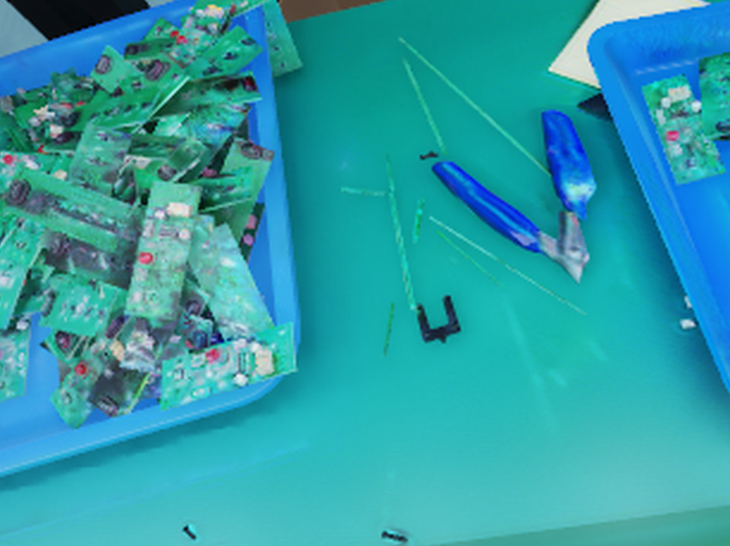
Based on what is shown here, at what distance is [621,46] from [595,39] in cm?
1.9

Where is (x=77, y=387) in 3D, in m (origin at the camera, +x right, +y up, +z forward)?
(-0.159, -0.063, 0.352)

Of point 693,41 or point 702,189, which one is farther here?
point 693,41

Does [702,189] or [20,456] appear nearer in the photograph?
[702,189]

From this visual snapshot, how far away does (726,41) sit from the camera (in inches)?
12.65

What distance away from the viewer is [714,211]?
11.43 inches

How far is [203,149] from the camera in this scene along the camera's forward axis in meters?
0.366

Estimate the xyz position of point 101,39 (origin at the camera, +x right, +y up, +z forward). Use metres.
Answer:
(-0.203, 0.187, 0.470)

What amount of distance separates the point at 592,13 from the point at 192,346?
34.6cm

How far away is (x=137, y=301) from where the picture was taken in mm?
323

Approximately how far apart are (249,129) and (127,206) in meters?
0.128

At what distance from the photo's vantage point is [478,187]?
1.132ft

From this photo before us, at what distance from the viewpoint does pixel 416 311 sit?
1.076ft

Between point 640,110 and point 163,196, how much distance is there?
287 millimetres

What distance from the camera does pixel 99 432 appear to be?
0.319 metres

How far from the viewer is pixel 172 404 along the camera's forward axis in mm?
310

